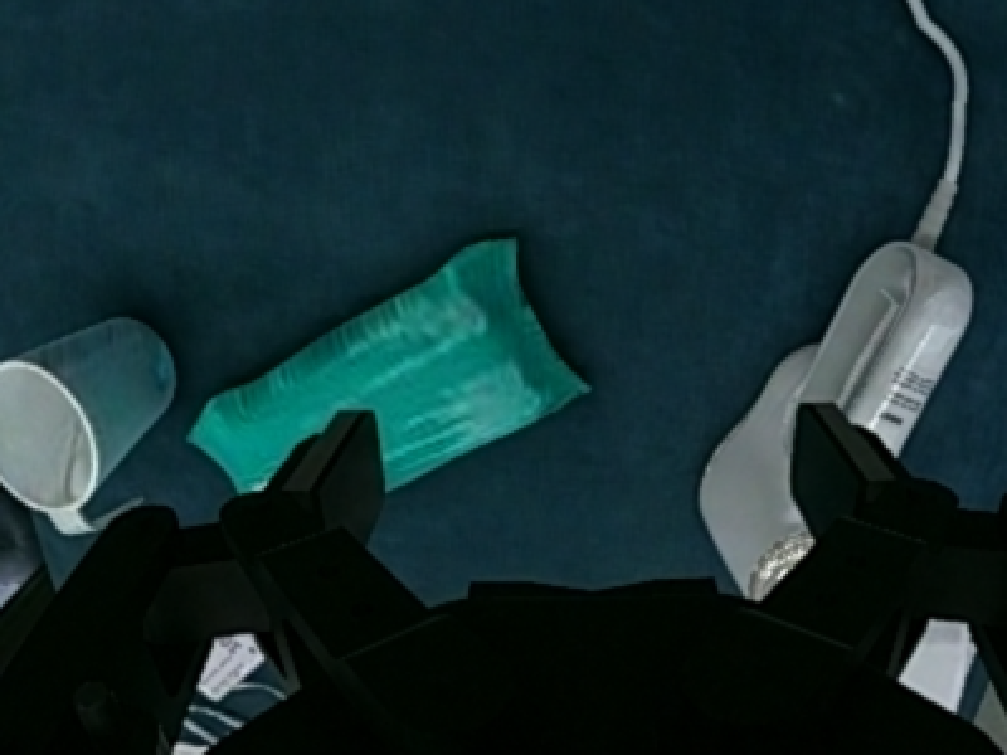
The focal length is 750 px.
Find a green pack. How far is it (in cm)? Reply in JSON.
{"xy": [449, 378], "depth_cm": 34.8}
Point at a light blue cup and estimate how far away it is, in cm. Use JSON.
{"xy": [104, 403], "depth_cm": 29.8}
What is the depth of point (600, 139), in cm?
35.1
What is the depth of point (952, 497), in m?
0.105
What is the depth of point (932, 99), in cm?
34.7
